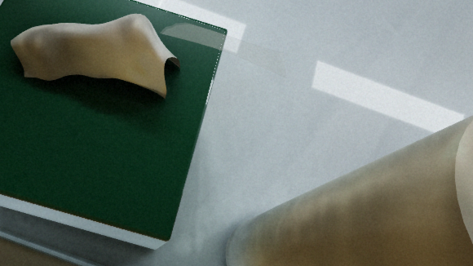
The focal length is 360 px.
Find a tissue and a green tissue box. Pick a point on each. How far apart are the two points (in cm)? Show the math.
Tissue: at (119, 39), depth ≈ 15.4 cm
Green tissue box: at (51, 170), depth ≈ 15.3 cm
Difference in the image plane ≈ 6.3 cm
Depth difference = 15.4 - 15.3 = 0.1 cm
Distance = sqrt(difference in the image plane^2 + depth difference^2) = sqrt(6.3^2 + 0.1^2) = 6.3 cm
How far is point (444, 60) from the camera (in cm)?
37.0
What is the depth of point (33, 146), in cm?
15.6
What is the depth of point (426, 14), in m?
0.393
